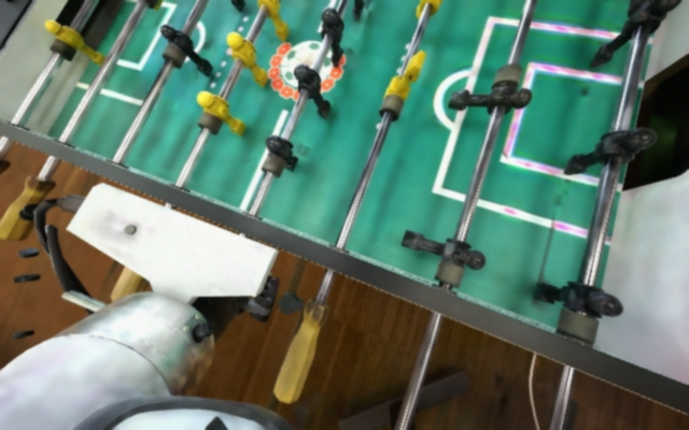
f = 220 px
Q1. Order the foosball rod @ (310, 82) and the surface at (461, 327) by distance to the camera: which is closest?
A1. The foosball rod @ (310, 82) sits closer.

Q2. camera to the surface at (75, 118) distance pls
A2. Around 17.3 inches.

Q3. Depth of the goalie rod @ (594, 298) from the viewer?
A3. Depth: 9.4 inches.

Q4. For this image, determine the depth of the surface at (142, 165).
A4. I'd say 19.5 inches.

